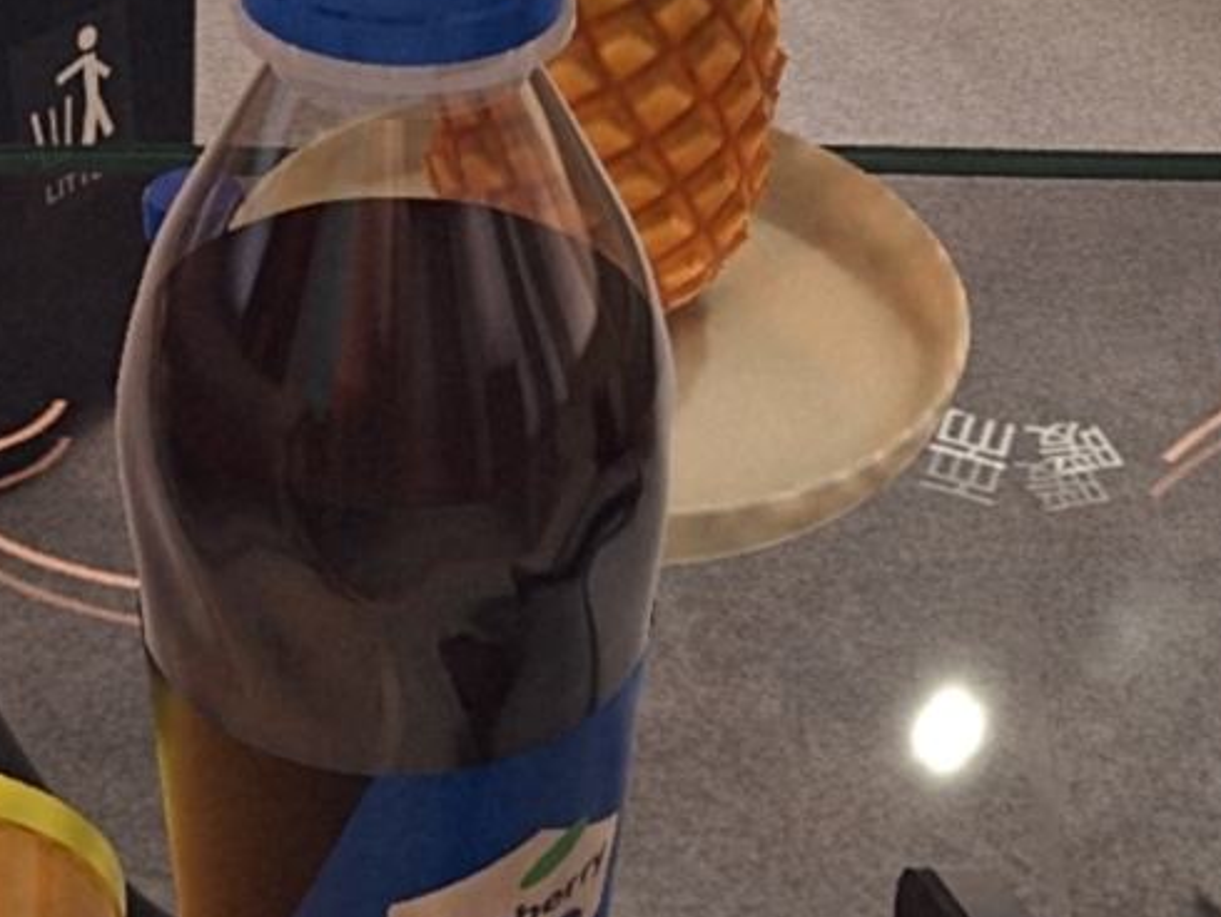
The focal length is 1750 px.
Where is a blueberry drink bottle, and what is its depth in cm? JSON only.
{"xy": [337, 462], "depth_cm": 17.0}
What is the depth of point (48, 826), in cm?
27.6
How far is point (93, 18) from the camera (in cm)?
90.4
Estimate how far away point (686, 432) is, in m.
0.44
